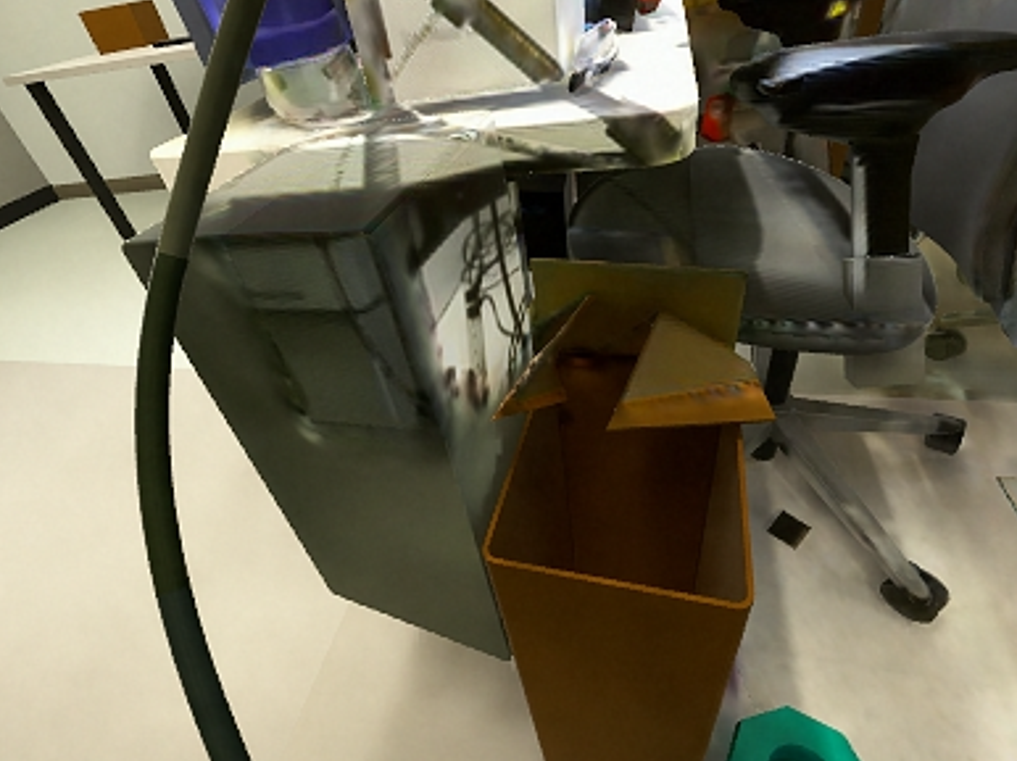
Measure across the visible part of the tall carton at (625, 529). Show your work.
Actual size ≈ 19.3 cm
Edge pixels: (493, 515), (750, 544)
Apparent size = √((750 - 493)² + (544 - 515)²) = 259 px
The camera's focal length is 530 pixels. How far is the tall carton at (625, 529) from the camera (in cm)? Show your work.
Depth = focal length · actual size / apparent size = 530 · 19.3 / 259 = 39.5 cm
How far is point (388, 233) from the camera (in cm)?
28.3
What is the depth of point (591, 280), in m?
0.520
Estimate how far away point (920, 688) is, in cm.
72.5
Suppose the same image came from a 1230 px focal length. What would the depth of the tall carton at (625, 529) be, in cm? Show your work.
Depth = focal length · actual size / apparent size = 1230 · 19.3 / 259 = 91.7 cm
